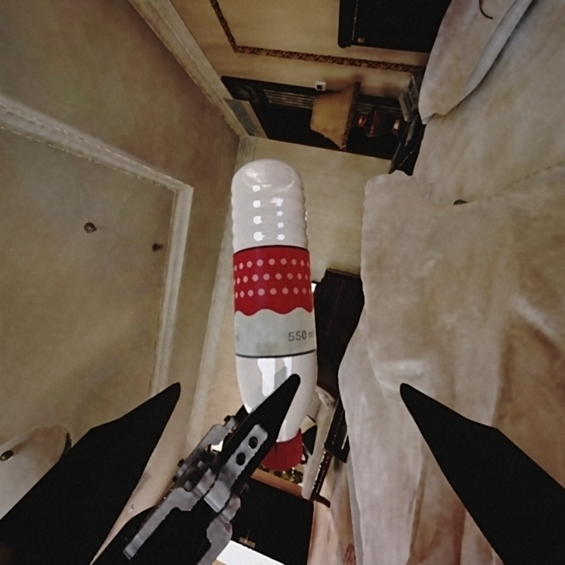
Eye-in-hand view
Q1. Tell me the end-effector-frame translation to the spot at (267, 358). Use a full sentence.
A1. You'd move 1.4 cm to the left, 1.1 cm down and 3.3 cm forward.

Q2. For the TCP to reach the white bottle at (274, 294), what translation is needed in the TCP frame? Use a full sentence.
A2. Expressed in the hand's own frame, the displacement to the white bottle at (274, 294) is 0.9 cm to the left, 2.9 cm up and 4.6 cm forward.

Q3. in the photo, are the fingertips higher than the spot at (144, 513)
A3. Yes.

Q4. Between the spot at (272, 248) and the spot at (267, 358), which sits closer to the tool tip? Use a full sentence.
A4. If you compare the spot at (272, 248) and the spot at (267, 358), the one nearest the gripper jaws is the spot at (267, 358).

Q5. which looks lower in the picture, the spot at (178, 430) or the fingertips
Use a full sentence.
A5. In the picture, the spot at (178, 430) appears lower than the fingertips.

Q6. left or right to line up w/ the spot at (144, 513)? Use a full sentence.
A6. To line up with the spot at (144, 513), the gripper must shift left.

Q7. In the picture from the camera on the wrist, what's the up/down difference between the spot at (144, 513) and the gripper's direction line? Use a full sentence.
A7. From the hand camera's perspective, the spot at (144, 513) is offset from the gripper centerline by 11.4 cm down.

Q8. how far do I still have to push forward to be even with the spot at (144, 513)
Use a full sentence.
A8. Along the tool axis, the spot at (144, 513) sits beyond the tool tip by 1.5 cm.

